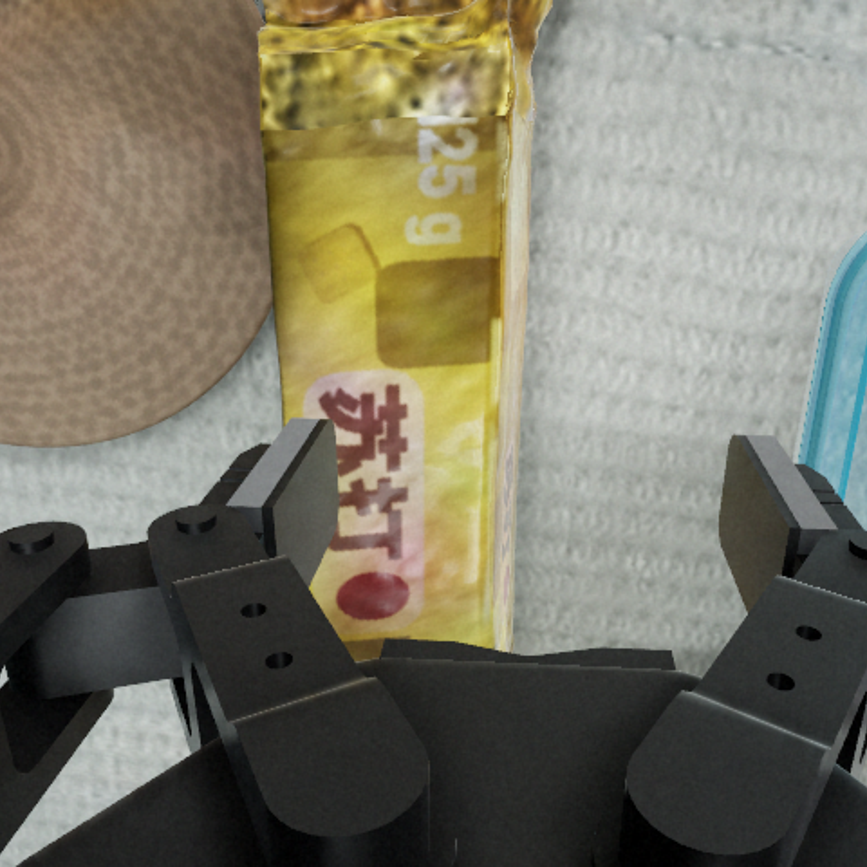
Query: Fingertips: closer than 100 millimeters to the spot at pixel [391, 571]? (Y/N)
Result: Y.
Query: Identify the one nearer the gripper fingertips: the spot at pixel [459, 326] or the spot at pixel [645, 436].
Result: The spot at pixel [459, 326].
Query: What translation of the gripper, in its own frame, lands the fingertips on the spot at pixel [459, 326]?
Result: Left 16 millimeters / up 16 millimeters / forward 41 millimeters.
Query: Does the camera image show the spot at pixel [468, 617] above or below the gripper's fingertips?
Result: Below.
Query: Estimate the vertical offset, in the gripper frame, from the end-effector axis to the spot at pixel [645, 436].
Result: Down 26 millimeters.
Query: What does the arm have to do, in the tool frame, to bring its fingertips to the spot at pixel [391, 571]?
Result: Left 34 millimeters / down 46 millimeters / forward 41 millimeters.
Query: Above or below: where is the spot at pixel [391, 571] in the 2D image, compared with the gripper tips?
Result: Below.
